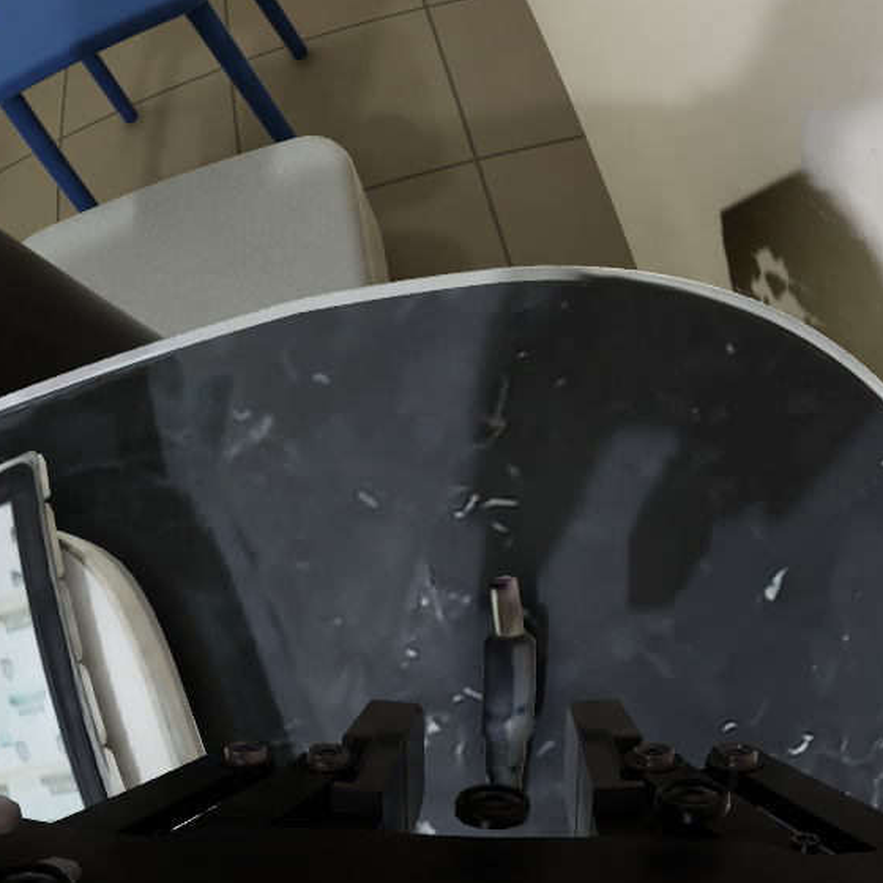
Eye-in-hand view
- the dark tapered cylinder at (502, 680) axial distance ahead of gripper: 2.3 centimetres
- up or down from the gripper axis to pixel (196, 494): Up
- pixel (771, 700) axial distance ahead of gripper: 3.2 centimetres
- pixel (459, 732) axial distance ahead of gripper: 3.1 centimetres
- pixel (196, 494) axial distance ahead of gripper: 3.6 centimetres
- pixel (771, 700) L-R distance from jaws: Right 5.9 centimetres
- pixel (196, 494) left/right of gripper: Left
